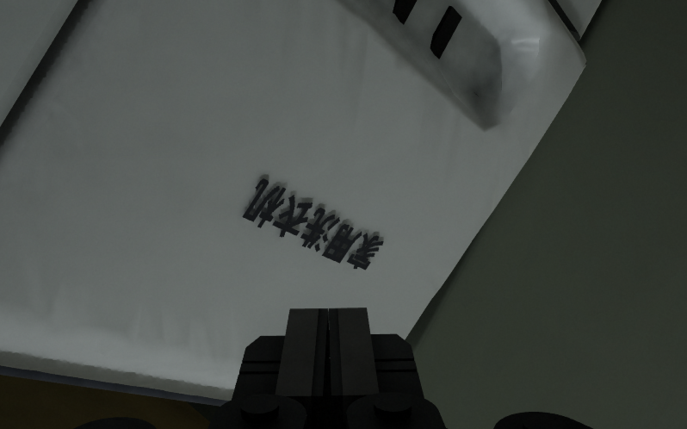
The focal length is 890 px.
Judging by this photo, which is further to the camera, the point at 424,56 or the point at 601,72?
the point at 601,72

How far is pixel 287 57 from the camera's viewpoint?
178 mm

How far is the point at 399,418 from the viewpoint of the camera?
112mm

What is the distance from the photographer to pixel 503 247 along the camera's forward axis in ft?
1.020

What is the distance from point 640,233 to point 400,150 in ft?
0.745

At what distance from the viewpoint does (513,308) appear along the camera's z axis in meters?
0.339

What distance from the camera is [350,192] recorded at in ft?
0.705

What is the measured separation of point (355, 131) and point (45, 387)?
0.144m

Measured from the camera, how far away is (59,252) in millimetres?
163

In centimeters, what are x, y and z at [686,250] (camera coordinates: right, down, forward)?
(18.2, 1.9, 47.3)

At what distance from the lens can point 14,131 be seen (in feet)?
0.482

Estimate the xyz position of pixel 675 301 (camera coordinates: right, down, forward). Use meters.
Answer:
(0.186, 0.048, 0.497)

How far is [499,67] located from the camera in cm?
24.8

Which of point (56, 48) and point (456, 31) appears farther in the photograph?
point (456, 31)

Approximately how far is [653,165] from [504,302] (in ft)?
0.350

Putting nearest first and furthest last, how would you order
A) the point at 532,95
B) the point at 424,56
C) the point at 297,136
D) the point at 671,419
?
the point at 297,136
the point at 424,56
the point at 532,95
the point at 671,419

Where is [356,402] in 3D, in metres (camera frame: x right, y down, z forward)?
(0.002, 0.025, 0.117)

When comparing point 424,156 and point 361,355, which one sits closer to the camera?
point 361,355

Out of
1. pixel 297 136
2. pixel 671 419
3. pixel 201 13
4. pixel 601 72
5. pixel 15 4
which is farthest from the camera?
pixel 671 419

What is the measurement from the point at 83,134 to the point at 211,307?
6.1 cm

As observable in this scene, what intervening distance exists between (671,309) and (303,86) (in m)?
0.376

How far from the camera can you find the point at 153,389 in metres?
0.234

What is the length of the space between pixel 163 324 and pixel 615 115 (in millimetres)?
209
